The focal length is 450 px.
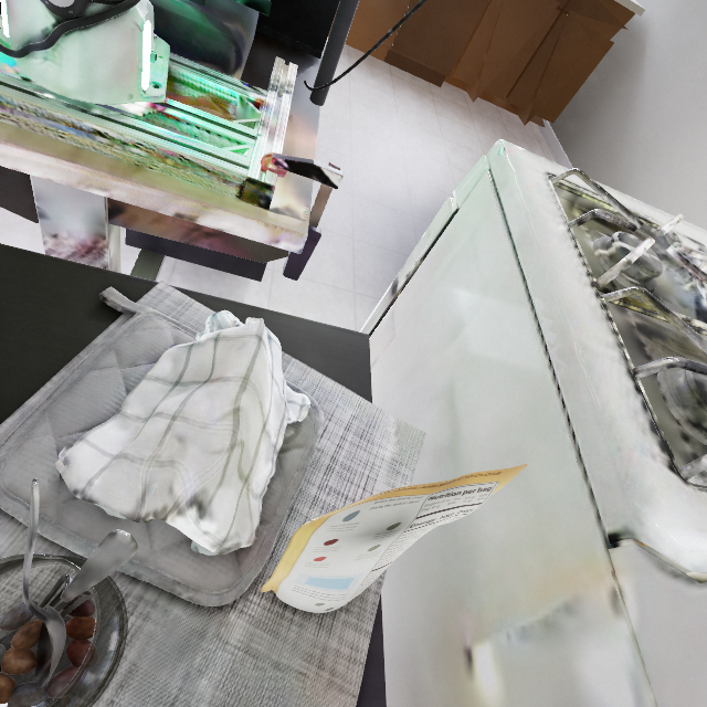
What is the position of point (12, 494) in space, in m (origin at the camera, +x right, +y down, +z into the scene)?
(-0.240, 0.099, 0.318)

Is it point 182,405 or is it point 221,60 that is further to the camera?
point 221,60

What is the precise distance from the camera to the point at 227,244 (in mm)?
656

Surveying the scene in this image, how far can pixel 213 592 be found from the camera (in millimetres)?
329

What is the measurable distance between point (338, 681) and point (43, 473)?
265 mm

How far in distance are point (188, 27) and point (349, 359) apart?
57.9cm

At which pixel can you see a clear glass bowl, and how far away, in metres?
(102,656), 0.229 metres

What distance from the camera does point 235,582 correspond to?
1.112ft

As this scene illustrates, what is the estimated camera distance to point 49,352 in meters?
0.39

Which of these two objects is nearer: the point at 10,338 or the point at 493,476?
the point at 493,476

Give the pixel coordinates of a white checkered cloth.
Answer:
[206,436]

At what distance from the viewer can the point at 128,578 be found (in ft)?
1.05

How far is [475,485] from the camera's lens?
27.0cm

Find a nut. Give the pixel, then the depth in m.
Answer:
(20, 615), 0.278 m

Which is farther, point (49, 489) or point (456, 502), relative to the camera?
point (49, 489)

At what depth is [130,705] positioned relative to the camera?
0.28 meters

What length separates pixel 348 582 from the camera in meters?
0.31

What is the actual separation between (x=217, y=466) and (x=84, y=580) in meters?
0.10

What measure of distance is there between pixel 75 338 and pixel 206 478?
21.0cm

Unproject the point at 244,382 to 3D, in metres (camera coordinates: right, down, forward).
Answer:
(-0.079, 0.021, 0.328)
